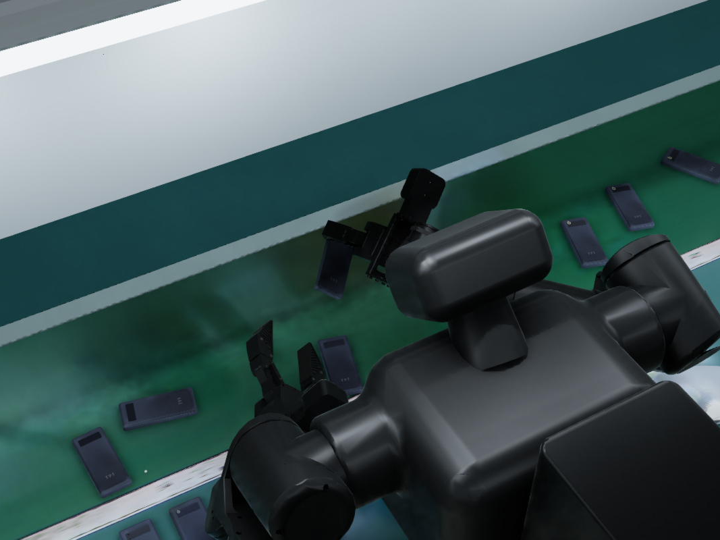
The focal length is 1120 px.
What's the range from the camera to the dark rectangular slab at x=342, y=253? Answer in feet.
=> 5.8 feet
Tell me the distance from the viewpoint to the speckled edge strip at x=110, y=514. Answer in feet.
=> 5.1 feet
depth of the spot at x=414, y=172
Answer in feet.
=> 5.2 feet
